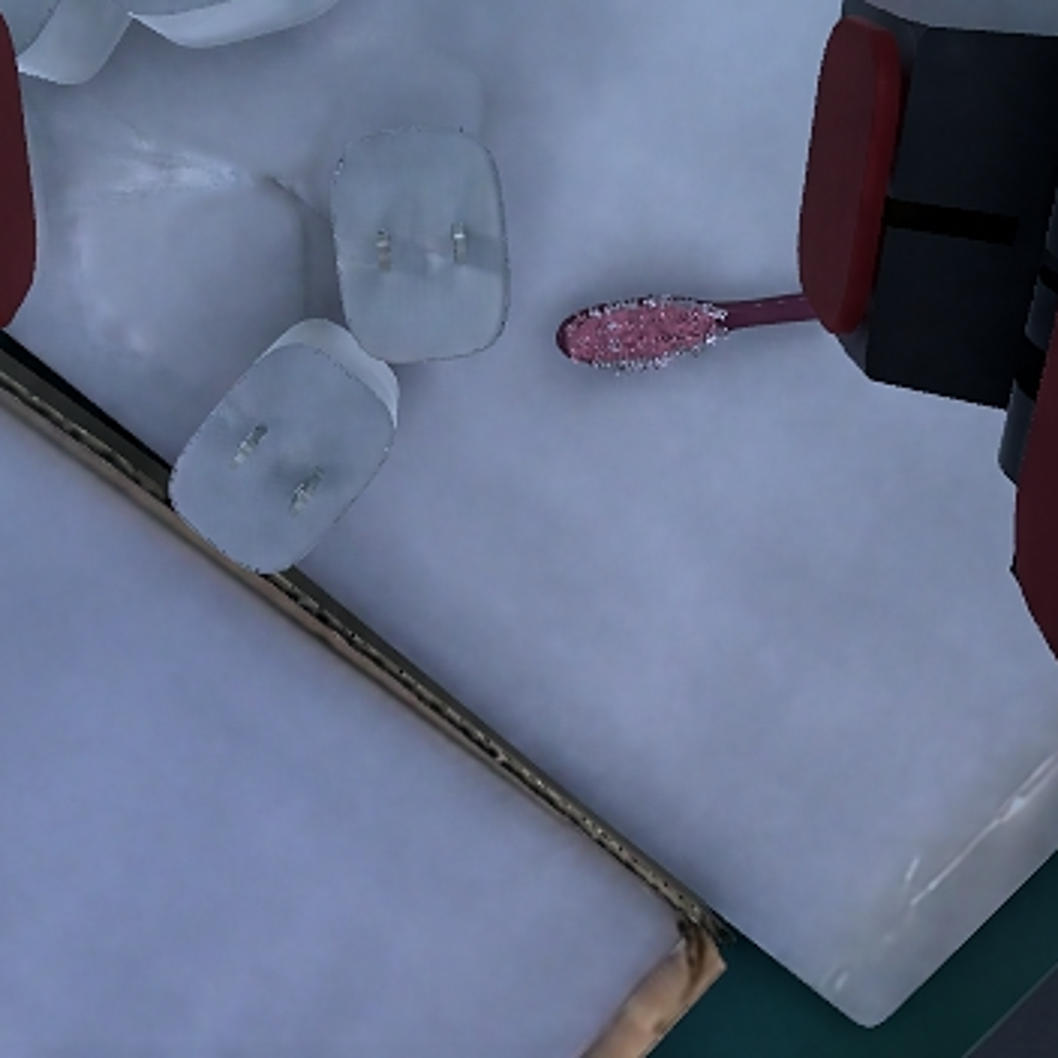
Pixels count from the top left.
Does the white power adapter at <416, 226> surpass 5 centimetres in width? Reply YES or NO. Answer: NO
Estimate depth: the white power adapter at <416, 226>. Answer: 21.5 centimetres
